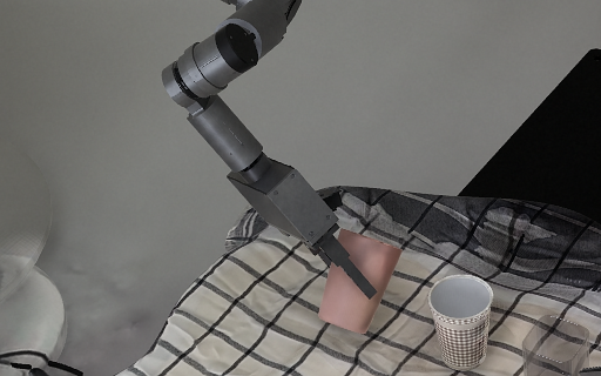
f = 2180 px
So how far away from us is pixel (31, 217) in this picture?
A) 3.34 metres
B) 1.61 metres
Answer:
A
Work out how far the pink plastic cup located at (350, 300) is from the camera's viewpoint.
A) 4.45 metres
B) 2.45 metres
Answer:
B
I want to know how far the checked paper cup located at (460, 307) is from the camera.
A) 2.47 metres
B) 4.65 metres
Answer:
A
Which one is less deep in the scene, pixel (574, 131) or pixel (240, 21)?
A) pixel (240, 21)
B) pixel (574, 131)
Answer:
A
